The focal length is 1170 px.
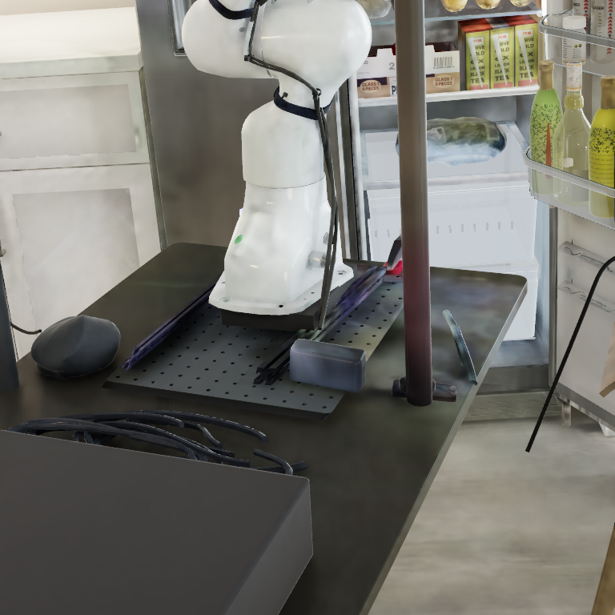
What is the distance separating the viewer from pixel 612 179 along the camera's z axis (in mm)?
2183

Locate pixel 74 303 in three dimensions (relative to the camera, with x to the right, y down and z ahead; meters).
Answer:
(-0.552, -0.010, 2.766)

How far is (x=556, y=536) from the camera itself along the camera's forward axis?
237.4 centimetres

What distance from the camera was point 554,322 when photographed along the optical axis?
2633 millimetres

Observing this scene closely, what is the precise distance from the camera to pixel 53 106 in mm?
2575

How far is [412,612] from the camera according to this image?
2183 mm

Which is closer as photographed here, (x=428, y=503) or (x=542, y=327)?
(x=428, y=503)

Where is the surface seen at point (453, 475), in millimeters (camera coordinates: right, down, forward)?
(326, 375, 2614)

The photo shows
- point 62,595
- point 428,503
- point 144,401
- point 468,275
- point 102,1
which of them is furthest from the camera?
point 102,1

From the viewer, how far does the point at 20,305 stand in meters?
2.768

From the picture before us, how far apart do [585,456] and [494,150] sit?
73.1 centimetres

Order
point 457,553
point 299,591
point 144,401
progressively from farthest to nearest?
point 457,553, point 144,401, point 299,591

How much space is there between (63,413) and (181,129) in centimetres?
116.0

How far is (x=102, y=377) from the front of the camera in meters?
1.513

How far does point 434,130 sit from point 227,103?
0.558 metres

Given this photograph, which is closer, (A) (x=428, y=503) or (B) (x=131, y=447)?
(B) (x=131, y=447)

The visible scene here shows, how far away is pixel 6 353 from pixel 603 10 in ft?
4.453

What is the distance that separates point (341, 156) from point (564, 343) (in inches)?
25.99

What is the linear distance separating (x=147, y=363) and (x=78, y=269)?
49.92 inches

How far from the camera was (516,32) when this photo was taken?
2.647 meters

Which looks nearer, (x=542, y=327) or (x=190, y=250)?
(x=190, y=250)

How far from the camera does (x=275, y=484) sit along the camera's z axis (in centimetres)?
109.7

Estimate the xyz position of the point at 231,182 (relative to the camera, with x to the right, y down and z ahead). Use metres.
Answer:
(-0.163, -0.266, 2.499)
